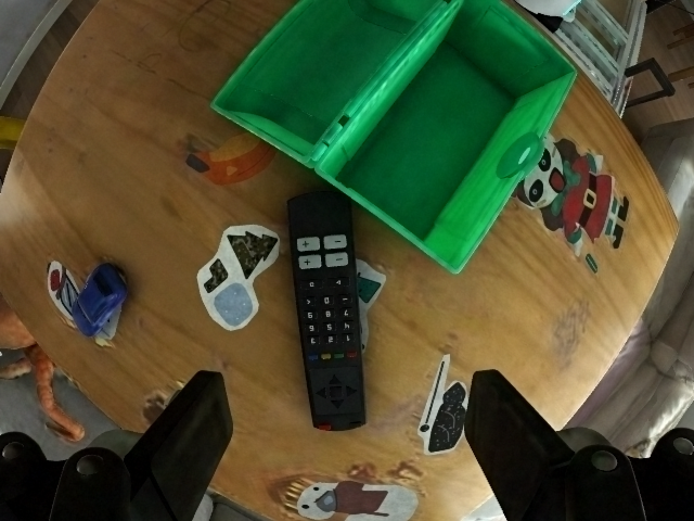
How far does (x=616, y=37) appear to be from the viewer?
32.2 cm

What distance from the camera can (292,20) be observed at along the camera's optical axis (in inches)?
5.47

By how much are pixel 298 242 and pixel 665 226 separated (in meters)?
0.352

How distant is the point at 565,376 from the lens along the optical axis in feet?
0.689

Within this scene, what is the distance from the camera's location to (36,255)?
180mm

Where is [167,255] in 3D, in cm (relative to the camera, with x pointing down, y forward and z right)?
(-0.3, 18.5, -12.1)

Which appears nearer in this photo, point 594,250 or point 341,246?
point 341,246

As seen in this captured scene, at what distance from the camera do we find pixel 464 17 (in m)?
0.134

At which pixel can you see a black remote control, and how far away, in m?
[328,292], 0.176 m

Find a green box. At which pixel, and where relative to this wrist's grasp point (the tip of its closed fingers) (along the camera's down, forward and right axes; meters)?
[377, 96], offset (-0.109, 0.041, 0.013)

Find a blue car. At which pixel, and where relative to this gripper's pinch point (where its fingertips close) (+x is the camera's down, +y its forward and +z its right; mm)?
[100,294], offset (-14, 85, -171)

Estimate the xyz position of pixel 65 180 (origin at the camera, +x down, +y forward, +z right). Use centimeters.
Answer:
(-6.5, 17.2, -23.0)

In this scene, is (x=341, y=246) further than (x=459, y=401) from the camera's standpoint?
No

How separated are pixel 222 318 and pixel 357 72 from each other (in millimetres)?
177

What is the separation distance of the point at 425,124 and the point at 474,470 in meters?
0.289

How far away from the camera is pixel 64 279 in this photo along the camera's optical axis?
0.184 meters

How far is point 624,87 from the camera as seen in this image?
0.330 metres

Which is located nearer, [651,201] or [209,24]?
[209,24]

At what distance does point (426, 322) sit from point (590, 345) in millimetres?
167

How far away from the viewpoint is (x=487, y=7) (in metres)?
0.116
